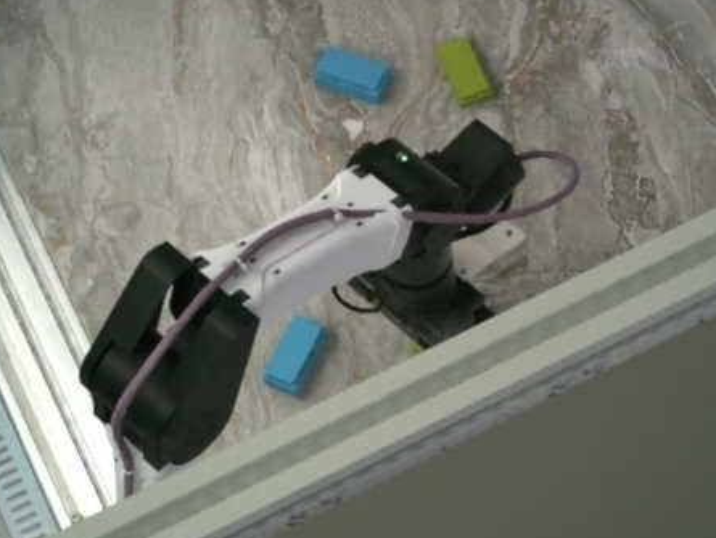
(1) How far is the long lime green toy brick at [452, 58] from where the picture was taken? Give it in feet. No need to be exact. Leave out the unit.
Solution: 7
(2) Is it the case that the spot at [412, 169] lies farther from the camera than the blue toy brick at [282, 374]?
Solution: no
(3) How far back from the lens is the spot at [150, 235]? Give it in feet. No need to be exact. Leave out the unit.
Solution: 7
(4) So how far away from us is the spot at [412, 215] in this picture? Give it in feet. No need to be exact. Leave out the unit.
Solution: 6
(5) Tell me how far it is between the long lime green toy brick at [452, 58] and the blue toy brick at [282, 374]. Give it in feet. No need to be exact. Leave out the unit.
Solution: 1
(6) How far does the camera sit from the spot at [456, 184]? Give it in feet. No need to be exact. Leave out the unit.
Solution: 6
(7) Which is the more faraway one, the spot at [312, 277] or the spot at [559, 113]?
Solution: spot at [559, 113]
